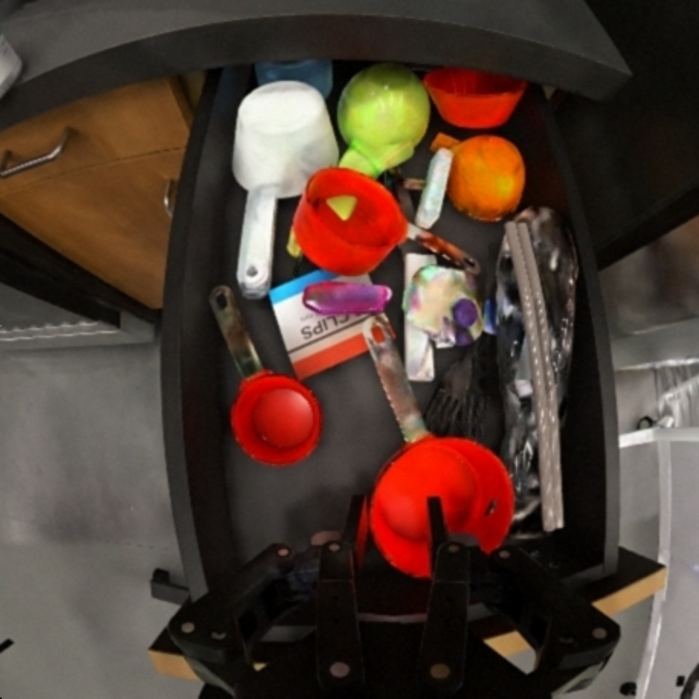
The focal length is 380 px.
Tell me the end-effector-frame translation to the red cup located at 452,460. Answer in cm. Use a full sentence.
It's 3.9 cm to the right, 1.9 cm down and 9.2 cm forward in the gripper's frame.
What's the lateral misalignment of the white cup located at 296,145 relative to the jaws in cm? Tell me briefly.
7.0 cm to the left, more or less.
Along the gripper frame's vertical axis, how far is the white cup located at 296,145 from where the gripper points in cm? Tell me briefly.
Move 20.4 cm up.
